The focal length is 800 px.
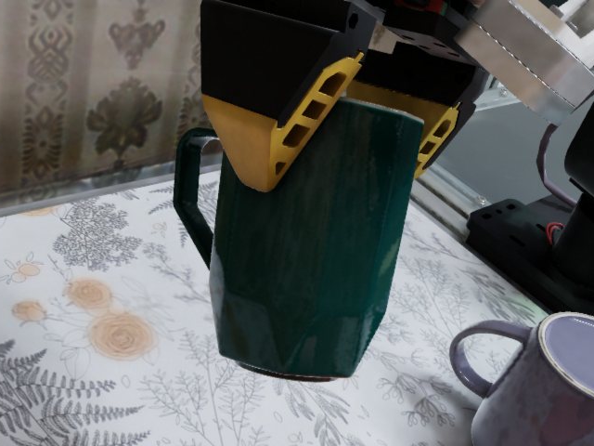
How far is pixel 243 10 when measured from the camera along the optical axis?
28.4cm

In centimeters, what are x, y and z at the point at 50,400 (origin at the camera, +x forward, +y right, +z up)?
(43.4, -13.3, -9.6)

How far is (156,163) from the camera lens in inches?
27.97

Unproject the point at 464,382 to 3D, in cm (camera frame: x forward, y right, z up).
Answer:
(50.3, 10.6, -10.1)

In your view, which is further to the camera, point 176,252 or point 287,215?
point 176,252

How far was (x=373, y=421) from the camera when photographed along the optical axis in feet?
1.574

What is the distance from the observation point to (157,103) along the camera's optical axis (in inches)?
26.40

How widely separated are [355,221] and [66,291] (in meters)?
0.264

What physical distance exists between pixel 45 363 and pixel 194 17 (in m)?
0.315

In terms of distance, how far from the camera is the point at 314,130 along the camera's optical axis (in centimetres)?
29.4

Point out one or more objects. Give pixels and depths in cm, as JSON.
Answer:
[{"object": "dark green mug", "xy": [316, 291], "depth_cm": 30.4}, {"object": "purple gray mug", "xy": [553, 392], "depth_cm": 42.4}]

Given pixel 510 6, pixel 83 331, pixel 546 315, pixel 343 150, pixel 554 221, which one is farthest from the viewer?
pixel 554 221

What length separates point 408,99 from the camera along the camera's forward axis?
36.8cm

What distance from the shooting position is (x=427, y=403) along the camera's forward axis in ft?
1.651

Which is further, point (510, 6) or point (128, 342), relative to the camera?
point (128, 342)

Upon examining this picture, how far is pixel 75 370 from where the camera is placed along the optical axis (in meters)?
0.456

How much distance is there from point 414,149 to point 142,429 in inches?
8.78

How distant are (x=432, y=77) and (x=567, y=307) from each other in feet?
1.055
